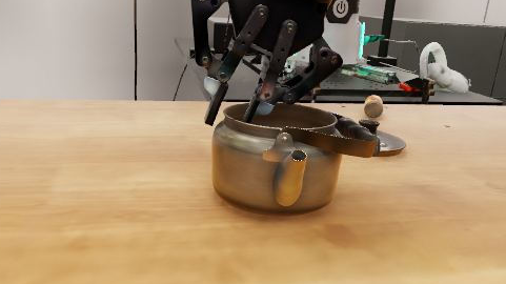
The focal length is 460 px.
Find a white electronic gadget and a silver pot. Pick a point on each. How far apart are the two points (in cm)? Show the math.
White electronic gadget: at (456, 81), depth ≈ 100.0 cm
Silver pot: at (308, 151), depth ≈ 35.0 cm
Difference in the image plane ≈ 43.1 cm
Depth difference = 100.0 - 35.0 = 65.0 cm
Total distance = √(difference in the image plane² + depth difference²) = √(43.1² + 65.0²) = 78.0 cm
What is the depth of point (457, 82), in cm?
99.9
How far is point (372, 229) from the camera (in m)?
0.362
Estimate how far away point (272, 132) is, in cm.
35.0
